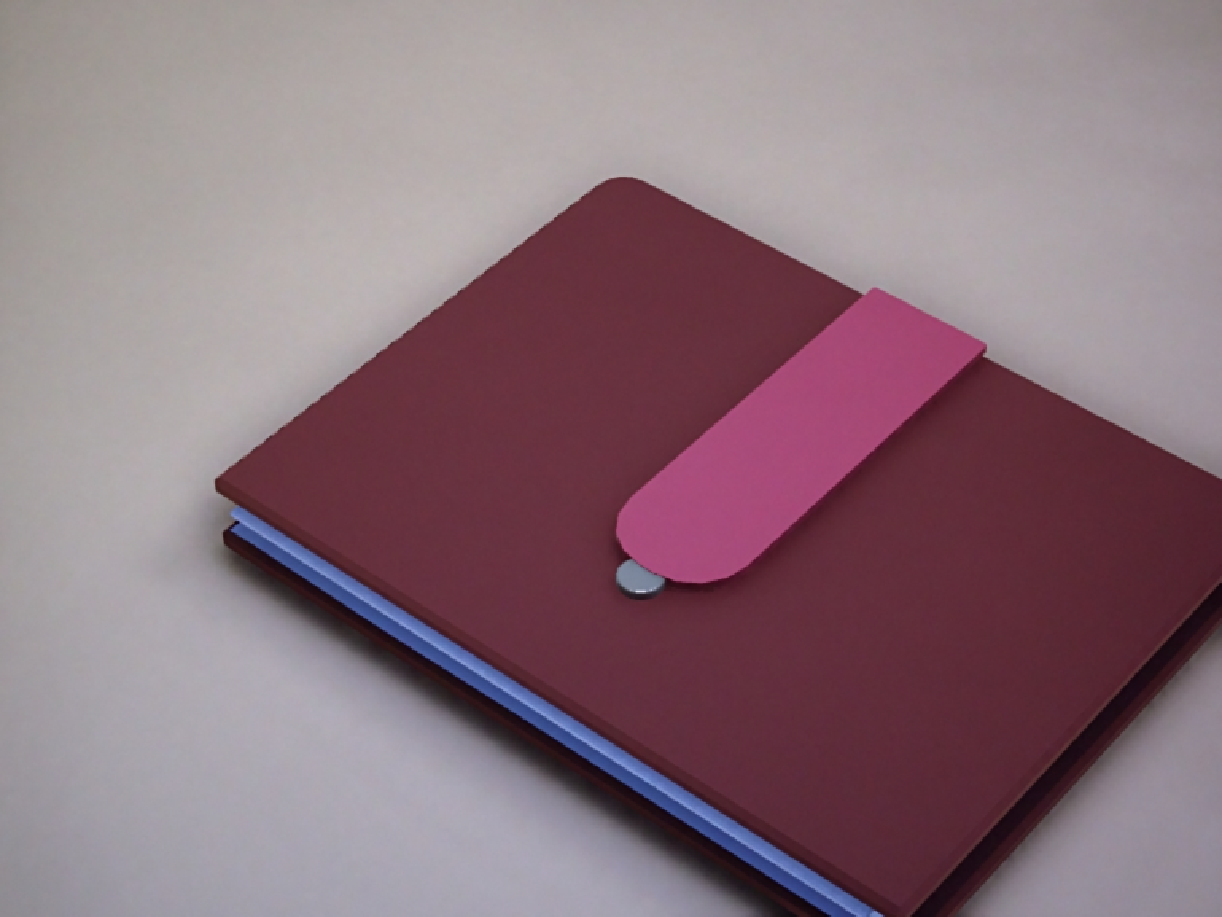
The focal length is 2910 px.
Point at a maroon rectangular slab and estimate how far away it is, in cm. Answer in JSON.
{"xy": [845, 484], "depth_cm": 35.7}
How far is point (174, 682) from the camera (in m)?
0.353
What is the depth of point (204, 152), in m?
0.426
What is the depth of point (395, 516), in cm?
35.4
